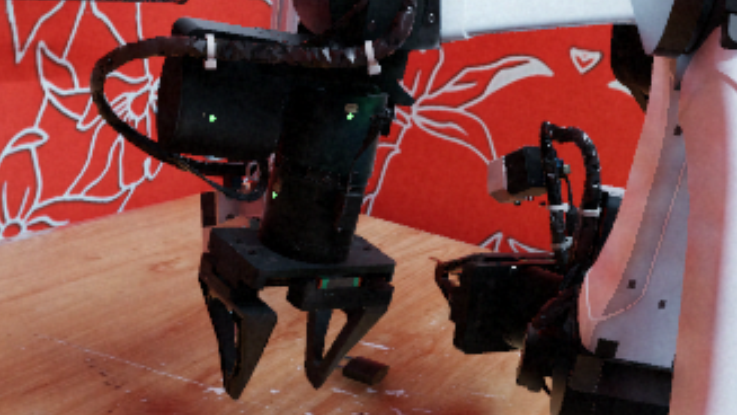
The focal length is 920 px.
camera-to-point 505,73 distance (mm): 1210
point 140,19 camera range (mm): 1103
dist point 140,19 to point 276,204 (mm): 642
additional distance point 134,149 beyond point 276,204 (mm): 602
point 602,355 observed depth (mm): 479
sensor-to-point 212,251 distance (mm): 554
